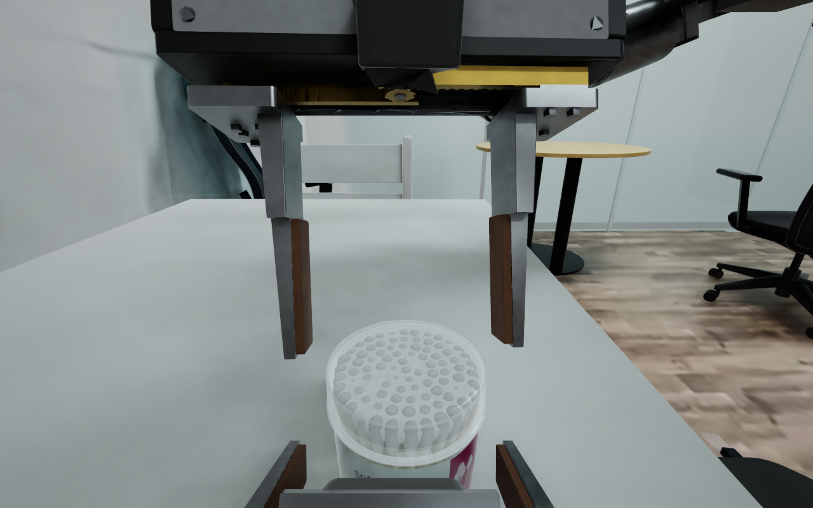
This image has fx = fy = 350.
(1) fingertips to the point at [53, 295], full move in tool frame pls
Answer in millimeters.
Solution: Left by 336 mm, then up by 36 mm, then forward by 198 mm
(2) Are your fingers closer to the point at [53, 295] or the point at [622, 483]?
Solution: The point at [622, 483]
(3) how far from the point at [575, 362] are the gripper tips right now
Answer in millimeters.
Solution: 160 mm
